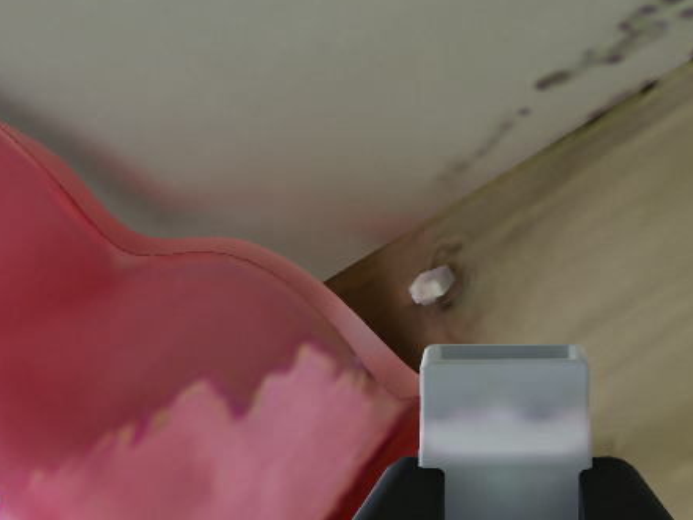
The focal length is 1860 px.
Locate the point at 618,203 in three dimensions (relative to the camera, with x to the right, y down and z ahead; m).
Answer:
(0.059, -0.012, 0.402)

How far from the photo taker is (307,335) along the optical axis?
425mm

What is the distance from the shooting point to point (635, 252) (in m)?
0.39

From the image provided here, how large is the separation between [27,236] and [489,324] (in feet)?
0.34

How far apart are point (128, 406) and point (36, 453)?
0.02m

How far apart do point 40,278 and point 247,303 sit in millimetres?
46

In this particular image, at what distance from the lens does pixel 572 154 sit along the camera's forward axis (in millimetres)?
421

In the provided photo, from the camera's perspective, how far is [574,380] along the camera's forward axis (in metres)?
0.11

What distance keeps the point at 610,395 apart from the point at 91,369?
0.12 metres

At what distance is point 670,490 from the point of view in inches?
13.89

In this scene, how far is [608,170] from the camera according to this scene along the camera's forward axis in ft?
1.34

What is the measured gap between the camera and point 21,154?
0.42m

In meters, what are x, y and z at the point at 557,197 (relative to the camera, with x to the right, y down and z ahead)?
(0.048, -0.014, 0.419)

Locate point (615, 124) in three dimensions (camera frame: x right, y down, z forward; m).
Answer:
(0.060, -0.030, 0.415)

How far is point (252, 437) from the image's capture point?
422 millimetres

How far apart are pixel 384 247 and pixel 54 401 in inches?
3.61

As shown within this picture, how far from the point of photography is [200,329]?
16.74 inches
